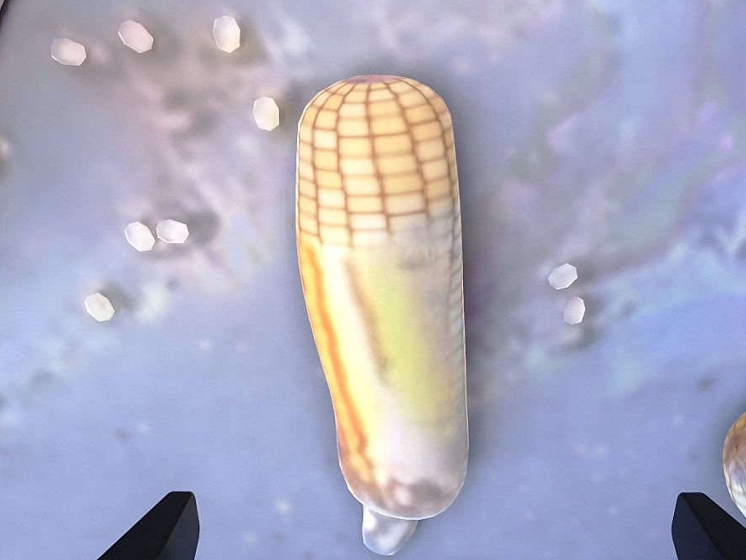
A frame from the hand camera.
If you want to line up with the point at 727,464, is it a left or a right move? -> right
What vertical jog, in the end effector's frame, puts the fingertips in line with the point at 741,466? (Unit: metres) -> 0.050 m down
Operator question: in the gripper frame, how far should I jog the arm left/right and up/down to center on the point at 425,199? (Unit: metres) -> 0.001 m left, then 0.036 m up
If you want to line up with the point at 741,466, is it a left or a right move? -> right
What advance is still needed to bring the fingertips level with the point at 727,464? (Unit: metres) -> about 0.073 m
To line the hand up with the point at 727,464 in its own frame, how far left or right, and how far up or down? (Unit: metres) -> 0.094 m right, then 0.054 m down
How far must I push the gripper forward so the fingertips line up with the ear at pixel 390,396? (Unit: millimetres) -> about 58 mm
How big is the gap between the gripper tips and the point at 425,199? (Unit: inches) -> about 2.9 in
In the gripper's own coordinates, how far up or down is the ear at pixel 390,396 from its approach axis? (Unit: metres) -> 0.018 m down
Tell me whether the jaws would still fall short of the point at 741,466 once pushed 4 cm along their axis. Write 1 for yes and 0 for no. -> 1
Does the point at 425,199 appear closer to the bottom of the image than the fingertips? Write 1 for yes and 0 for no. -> 0
